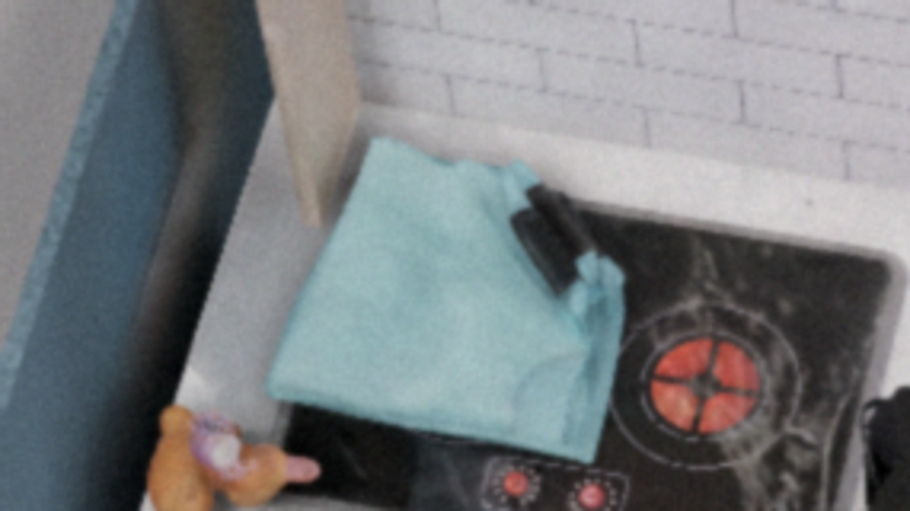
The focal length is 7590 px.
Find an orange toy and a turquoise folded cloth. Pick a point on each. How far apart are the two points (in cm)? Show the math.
Orange toy: pixel (260, 474), depth ≈ 357.1 cm
Turquoise folded cloth: pixel (493, 257), depth ≈ 363.7 cm
Gap across the image ≈ 14.9 cm
Depth gap = 363.7 - 357.1 = 6.6 cm
Distance = √(gap across the image² + depth gap²) = √(14.9² + 6.6²) = 16.3 cm
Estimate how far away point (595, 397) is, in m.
3.611
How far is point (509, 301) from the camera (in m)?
3.623
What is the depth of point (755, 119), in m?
3.649
